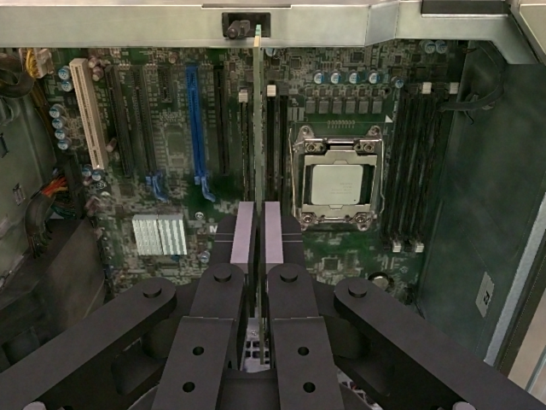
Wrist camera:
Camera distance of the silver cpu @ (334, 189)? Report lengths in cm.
approximately 39.4 centimeters
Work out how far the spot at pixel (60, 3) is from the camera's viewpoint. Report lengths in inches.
approximately 7.4 inches
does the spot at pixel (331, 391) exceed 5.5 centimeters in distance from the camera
yes
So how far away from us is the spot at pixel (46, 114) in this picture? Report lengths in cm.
approximately 35.9 centimeters
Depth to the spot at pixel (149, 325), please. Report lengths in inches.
approximately 4.6 inches
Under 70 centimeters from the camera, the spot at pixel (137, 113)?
yes
